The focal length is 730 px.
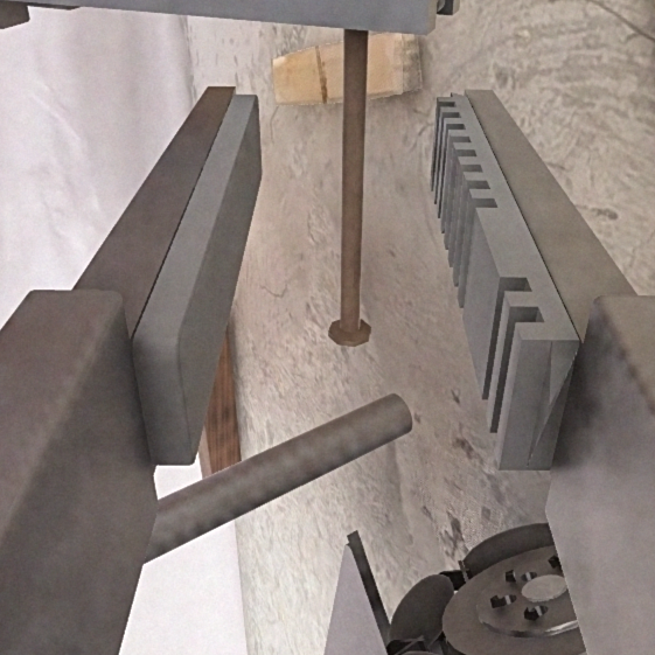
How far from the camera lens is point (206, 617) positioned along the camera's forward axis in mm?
1402

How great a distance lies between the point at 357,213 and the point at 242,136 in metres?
0.023

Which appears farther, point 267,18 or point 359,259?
point 359,259

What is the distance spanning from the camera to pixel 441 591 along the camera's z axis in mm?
414

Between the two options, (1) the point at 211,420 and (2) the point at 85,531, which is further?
(1) the point at 211,420

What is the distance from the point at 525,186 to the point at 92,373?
4.4 centimetres

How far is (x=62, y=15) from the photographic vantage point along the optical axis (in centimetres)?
77.1

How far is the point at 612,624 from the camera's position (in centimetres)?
4.3

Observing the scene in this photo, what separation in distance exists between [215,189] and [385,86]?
1.422 ft

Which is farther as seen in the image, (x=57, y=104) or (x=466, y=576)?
(x=57, y=104)

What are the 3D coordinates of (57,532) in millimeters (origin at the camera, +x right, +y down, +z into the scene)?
(-13, 10, 36)

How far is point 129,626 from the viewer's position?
132.5 centimetres

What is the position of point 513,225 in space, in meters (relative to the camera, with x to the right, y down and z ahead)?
(0.016, -0.009, 0.062)

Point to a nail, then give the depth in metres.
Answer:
(352,246), 0.100 metres

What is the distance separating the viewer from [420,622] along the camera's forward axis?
390 millimetres

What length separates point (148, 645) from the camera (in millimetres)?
1379

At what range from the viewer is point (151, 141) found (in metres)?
0.872

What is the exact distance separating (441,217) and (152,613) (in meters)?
1.393
